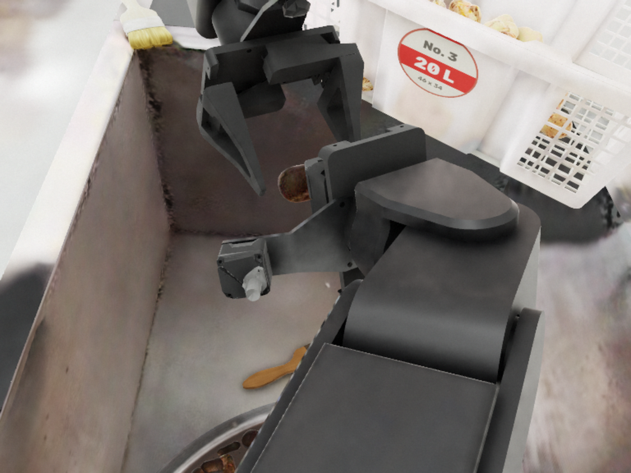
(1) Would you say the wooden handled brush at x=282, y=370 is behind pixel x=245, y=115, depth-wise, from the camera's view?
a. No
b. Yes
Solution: b. Yes
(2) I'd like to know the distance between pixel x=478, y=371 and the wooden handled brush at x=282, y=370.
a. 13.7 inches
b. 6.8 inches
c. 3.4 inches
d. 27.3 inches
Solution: d. 27.3 inches
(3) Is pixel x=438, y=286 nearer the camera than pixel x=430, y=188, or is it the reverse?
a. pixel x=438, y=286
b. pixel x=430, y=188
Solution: a. pixel x=438, y=286
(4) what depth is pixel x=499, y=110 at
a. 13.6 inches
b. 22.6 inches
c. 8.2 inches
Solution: b. 22.6 inches
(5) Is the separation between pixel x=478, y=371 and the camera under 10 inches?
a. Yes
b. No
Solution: a. Yes
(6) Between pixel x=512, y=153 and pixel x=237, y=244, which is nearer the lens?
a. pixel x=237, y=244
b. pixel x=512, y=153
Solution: a. pixel x=237, y=244
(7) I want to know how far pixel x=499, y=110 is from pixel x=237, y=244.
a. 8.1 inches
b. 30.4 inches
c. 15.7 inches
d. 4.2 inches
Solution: c. 15.7 inches
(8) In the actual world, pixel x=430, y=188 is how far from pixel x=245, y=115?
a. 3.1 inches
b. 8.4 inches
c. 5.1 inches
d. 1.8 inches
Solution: b. 8.4 inches
